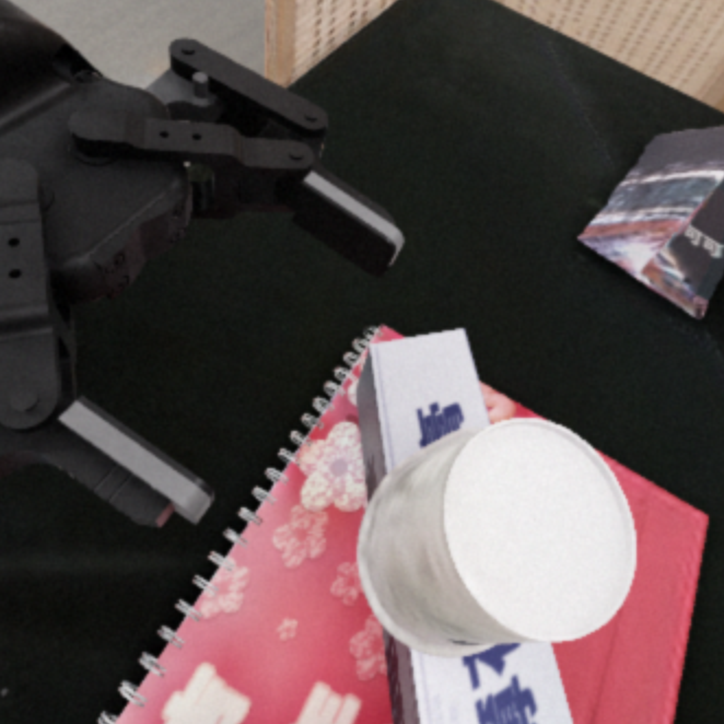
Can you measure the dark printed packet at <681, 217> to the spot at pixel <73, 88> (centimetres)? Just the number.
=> 31.6
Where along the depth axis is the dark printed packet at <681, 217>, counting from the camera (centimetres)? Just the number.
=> 30.3
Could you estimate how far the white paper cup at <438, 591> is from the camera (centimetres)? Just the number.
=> 15.9
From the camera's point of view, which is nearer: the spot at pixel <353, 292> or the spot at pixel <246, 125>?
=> spot at pixel <246, 125>
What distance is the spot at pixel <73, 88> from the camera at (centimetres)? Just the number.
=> 16.1
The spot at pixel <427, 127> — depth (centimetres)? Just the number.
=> 40.2
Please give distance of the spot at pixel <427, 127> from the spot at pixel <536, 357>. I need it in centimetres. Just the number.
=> 20.5
